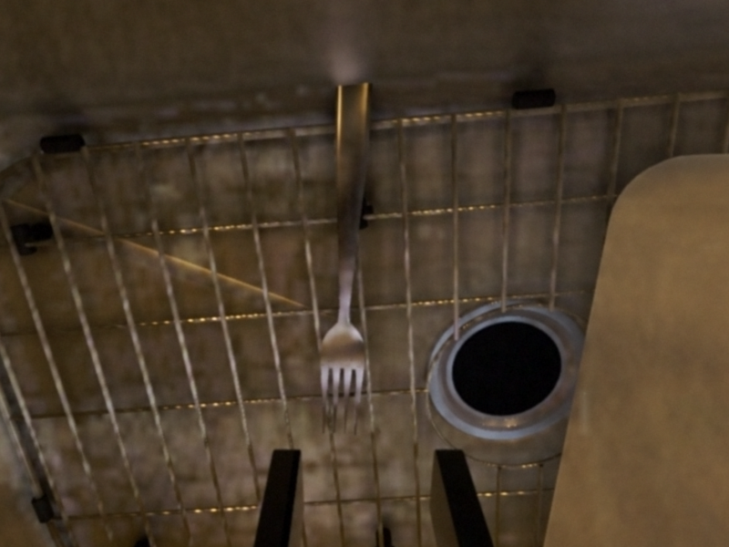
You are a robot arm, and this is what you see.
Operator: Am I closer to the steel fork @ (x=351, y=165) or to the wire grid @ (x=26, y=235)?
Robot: The answer is the steel fork.
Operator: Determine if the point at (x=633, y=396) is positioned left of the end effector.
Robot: No.
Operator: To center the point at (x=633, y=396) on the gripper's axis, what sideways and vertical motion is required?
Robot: The in-plane displacement from the gripper axis to the point at (x=633, y=396) amounts to 12.0 cm to the right and 3.3 cm down.
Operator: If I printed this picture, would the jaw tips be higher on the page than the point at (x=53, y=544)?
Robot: Yes.
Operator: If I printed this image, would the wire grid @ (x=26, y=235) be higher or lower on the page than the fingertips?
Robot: The wire grid @ (x=26, y=235) is higher in the image.
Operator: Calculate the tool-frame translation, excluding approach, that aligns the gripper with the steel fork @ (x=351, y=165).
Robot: It's 0.2 cm to the left and 5.4 cm up in the gripper's frame.
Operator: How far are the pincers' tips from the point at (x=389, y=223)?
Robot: Around 16.7 cm to the point at (x=389, y=223).
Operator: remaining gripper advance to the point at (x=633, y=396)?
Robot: Something like 6.9 cm.
